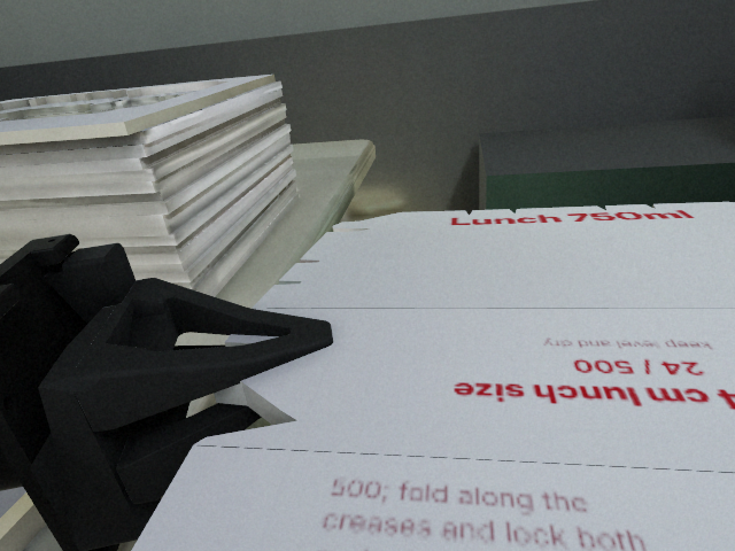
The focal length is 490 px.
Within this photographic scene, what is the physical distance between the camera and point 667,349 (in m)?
0.156

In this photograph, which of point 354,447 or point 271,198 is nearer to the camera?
point 354,447

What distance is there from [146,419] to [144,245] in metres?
0.334

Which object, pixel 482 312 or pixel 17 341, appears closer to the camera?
pixel 17 341

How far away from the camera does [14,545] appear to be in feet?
0.912

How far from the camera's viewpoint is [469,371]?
156 mm

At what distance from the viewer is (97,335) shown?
157 mm

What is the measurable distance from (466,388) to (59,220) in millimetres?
465

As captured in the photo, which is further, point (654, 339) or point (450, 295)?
point (450, 295)

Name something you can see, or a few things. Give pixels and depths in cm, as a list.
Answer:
- piled frames (83, 157): 43.3 cm

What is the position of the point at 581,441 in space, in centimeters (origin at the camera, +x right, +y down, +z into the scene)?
(5.6, 4.3, 12.6)

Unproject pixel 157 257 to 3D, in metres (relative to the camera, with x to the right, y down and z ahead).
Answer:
(-0.202, -0.017, 0.473)

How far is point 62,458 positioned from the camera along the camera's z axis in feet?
0.502

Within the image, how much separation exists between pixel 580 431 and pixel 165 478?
13.0 cm

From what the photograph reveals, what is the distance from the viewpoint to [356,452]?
0.130m

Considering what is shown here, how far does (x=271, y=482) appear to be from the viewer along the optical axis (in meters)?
0.125

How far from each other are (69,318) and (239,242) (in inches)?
16.25

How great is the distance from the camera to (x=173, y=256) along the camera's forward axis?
0.469 metres
